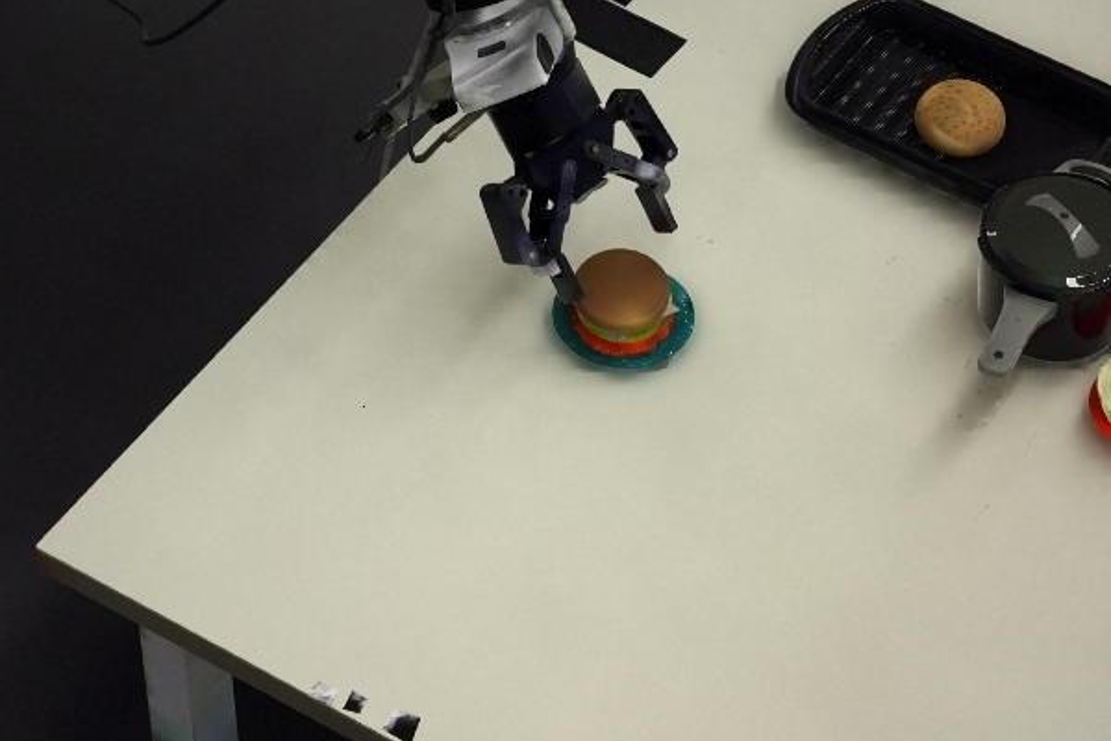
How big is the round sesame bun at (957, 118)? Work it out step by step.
Real span ≈ 6.6 cm
Edges: (914, 118), (1005, 118)
Apparent span = 1005 − 914 = 91 px
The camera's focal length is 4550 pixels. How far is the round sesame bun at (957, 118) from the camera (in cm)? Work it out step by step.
Distance = focal length × real span / apparent span = 4550 × 6.6 / 91 = 330.0 cm
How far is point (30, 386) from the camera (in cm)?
422.7
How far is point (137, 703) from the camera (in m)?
3.982
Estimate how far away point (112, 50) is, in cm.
451.6
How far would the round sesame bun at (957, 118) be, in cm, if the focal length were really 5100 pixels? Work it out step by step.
Distance = focal length × real span / apparent span = 5100 × 6.6 / 91 = 369.9 cm
